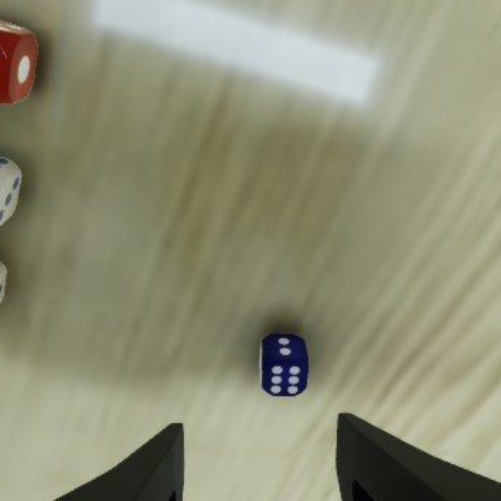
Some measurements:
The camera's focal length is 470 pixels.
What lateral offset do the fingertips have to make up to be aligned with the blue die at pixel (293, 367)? Right: 0.9 centimeters
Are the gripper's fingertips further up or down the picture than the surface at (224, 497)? Up
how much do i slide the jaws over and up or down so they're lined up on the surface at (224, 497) Left: 0.9 centimeters; down: 5.2 centimeters
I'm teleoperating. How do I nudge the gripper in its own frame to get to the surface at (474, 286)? Right: 5.8 centimeters; up: 3.0 centimeters; forward: 2.3 centimeters
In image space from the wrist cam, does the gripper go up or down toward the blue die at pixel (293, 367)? Up
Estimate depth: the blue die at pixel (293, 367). Around 11.9 centimeters
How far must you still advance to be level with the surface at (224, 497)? Around 4.3 centimeters
